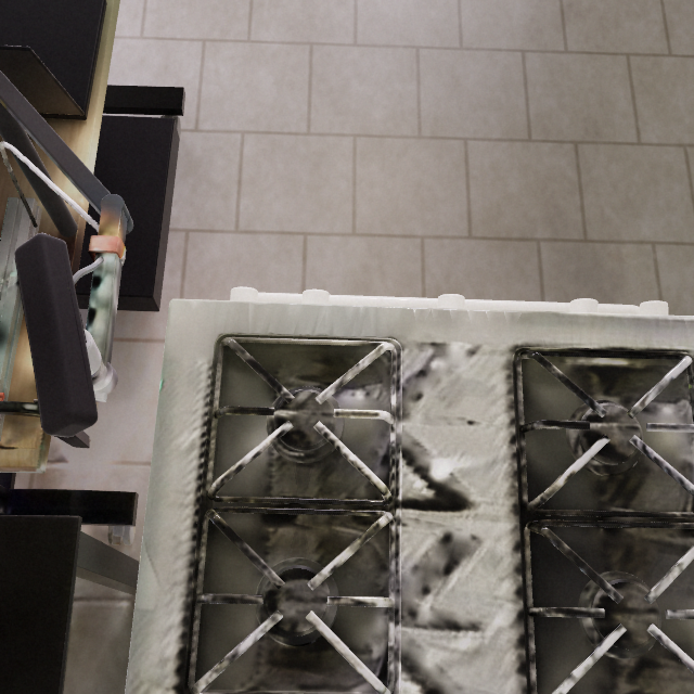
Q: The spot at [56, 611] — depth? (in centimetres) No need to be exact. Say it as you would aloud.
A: One hundred eight centimetres
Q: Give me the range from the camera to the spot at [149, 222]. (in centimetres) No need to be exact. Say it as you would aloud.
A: One hundred eighty-eight centimetres
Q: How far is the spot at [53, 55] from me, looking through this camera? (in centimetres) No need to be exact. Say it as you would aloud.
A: One hundred thirty-eight centimetres
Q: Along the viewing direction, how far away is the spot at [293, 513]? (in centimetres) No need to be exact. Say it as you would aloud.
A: Ninety-seven centimetres
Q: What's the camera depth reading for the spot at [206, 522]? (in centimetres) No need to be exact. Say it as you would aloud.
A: Ninety-six centimetres
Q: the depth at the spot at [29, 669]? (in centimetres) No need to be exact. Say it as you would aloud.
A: One hundred five centimetres
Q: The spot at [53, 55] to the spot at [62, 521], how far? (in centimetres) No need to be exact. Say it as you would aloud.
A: Seventy-eight centimetres
